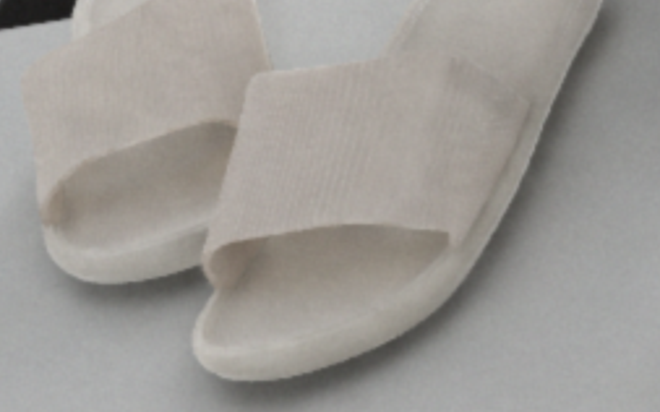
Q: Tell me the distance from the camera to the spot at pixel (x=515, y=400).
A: ~5.7 ft.
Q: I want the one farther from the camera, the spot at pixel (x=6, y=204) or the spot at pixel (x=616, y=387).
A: The spot at pixel (x=6, y=204).
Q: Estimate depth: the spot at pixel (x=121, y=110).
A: ~6.4 ft.
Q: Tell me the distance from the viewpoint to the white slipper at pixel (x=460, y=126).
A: ~6.0 ft.
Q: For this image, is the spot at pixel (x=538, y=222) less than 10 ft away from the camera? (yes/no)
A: Yes.
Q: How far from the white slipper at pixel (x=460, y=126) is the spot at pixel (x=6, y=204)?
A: ~0.8 ft.
